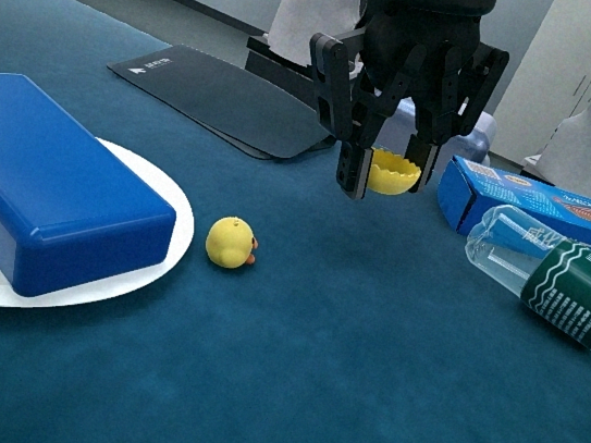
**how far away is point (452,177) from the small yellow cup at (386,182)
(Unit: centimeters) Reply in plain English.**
The 3D distance between the small yellow cup at (386,182) and point (452,177) comes to 24.7 cm.

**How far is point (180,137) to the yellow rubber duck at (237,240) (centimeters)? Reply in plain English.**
Measured point to point, point (180,137) and the yellow rubber duck at (237,240) are 20.2 cm apart.

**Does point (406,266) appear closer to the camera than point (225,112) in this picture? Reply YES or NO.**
YES

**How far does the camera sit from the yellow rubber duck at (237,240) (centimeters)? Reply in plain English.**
The estimated depth of the yellow rubber duck at (237,240) from the camera is 33.5 cm.

